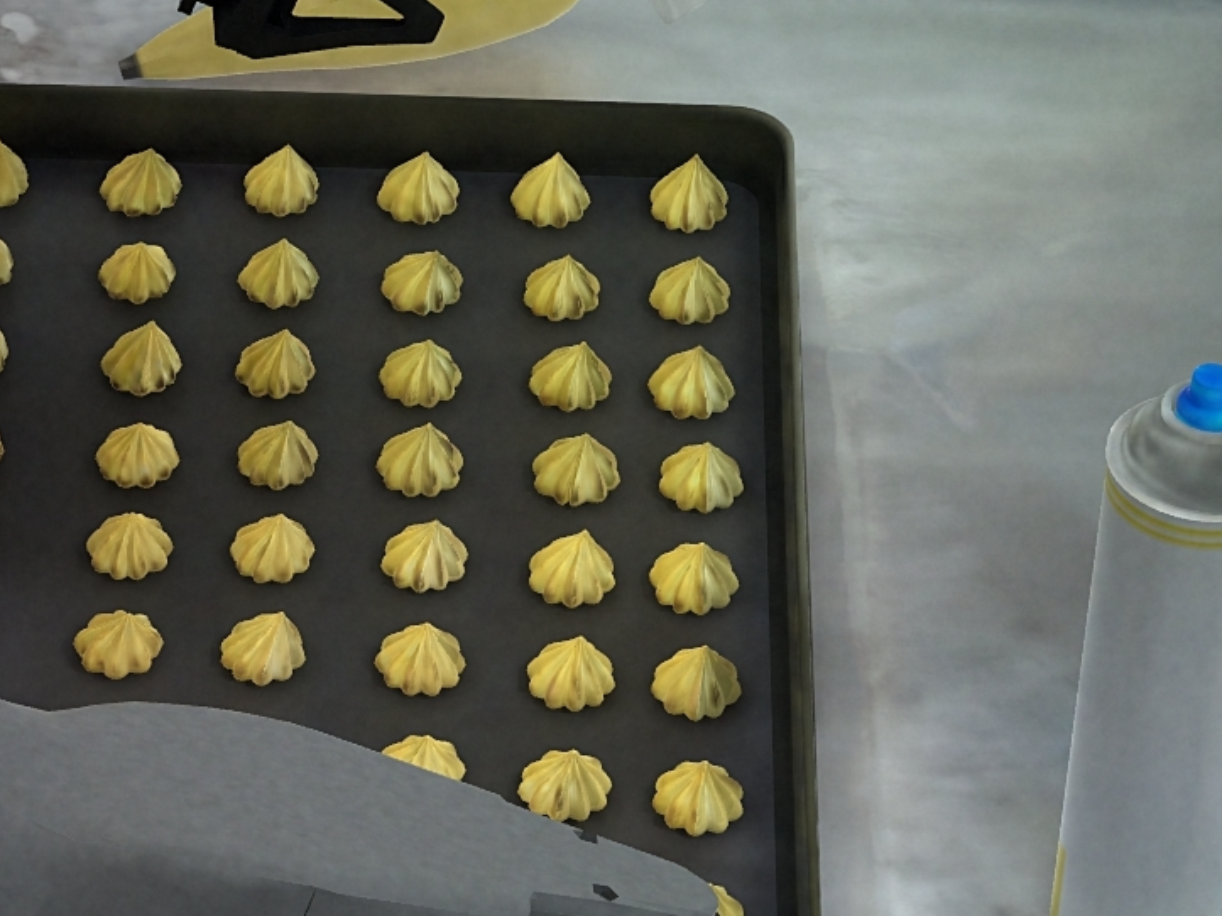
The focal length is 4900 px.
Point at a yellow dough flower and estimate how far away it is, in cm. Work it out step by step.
Pixel: (278, 188)
Opposite edges: (257, 210), (305, 162)
Size in the image = sqrt((305 - 257)^2 + (210 - 162)^2) = 68 px
True size: about 3.1 cm
Depth = focal length * true size / size in the image = 4900 * 3.1 / 68 = 223.4 cm
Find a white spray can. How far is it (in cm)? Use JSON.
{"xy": [1205, 648], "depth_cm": 169.2}
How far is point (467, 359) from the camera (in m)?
2.07
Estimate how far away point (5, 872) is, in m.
1.21
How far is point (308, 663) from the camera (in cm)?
191.6
